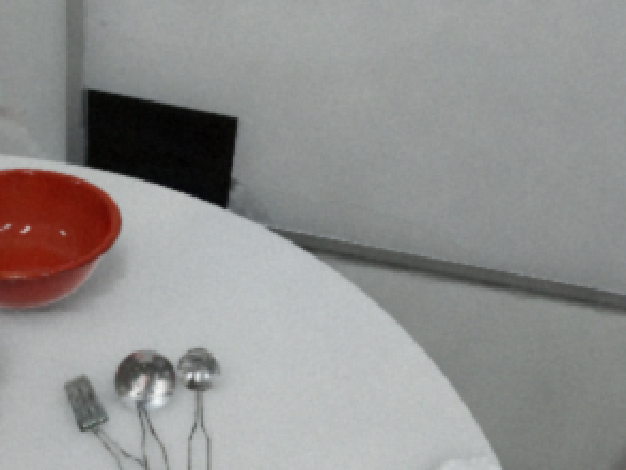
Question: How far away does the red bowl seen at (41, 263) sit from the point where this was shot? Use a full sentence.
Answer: The red bowl seen at (41, 263) lies at roughly 28.2 inches from the camera.

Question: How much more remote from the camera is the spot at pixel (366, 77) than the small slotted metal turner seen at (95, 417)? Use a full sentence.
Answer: The depth of the spot at pixel (366, 77) exceeds that of the small slotted metal turner seen at (95, 417) by 16.9 inches.

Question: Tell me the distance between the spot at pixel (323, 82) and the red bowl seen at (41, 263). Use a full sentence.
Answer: The distance separating the spot at pixel (323, 82) and the red bowl seen at (41, 263) is roughly 18.0 inches.

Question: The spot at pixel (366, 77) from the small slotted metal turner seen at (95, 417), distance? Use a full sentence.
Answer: Measured point to point, the spot at pixel (366, 77) and the small slotted metal turner seen at (95, 417) are 23.3 inches apart.

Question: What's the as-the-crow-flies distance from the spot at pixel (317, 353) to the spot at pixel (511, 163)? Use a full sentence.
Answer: The vector from the spot at pixel (317, 353) to the spot at pixel (511, 163) has a length of 19.5 inches.

